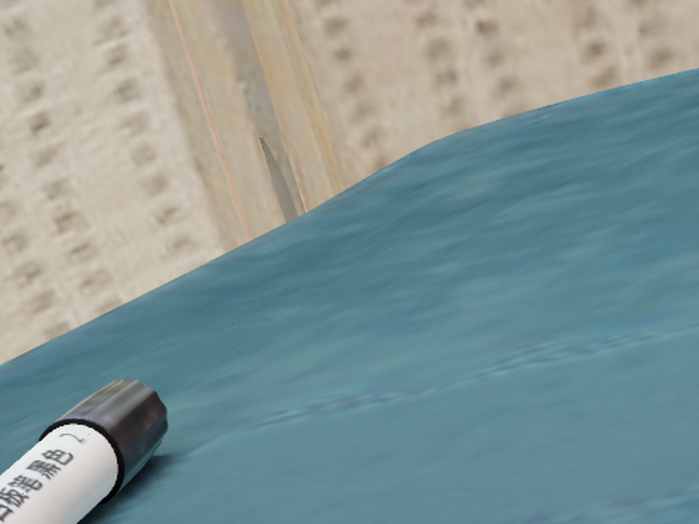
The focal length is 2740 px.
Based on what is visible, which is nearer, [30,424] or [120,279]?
[30,424]

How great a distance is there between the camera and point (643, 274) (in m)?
0.56

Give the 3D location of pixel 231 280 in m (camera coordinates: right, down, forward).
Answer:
(-0.031, 0.005, 0.727)

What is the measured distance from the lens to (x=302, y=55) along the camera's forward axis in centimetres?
103.6

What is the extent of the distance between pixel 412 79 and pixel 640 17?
10.9 cm

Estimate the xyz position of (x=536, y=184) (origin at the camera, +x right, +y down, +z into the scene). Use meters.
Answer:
(0.049, -0.020, 0.721)

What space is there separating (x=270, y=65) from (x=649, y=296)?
1.713ft

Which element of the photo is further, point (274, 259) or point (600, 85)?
point (600, 85)

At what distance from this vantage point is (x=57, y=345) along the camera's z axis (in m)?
0.70

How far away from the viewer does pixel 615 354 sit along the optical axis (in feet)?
1.62

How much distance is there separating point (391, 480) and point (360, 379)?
91 millimetres

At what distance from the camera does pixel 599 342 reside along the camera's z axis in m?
0.51

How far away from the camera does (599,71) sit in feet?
3.10

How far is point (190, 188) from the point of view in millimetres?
1025

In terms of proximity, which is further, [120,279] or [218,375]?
[120,279]

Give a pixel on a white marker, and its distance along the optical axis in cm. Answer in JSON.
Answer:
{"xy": [45, 481], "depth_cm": 47.9}

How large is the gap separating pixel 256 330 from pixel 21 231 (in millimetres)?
357

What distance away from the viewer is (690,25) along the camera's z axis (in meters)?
0.91
